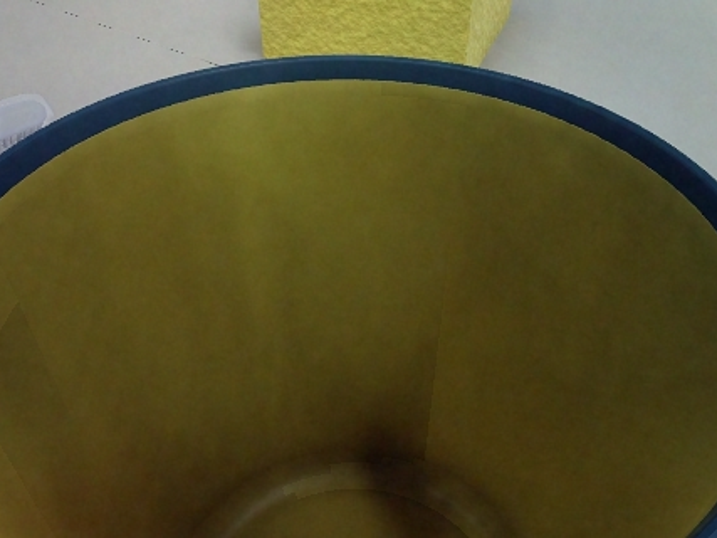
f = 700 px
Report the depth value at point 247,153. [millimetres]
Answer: Point 247,153 sits about 103 millimetres away.
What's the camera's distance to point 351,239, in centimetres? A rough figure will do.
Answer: I'd say 12 centimetres.
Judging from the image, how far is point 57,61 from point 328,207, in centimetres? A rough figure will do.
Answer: The distance is about 27 centimetres.
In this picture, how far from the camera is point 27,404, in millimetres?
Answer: 82 millimetres, roughly.
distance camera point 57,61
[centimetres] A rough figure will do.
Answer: Around 33 centimetres.
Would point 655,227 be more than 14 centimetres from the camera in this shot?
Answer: no
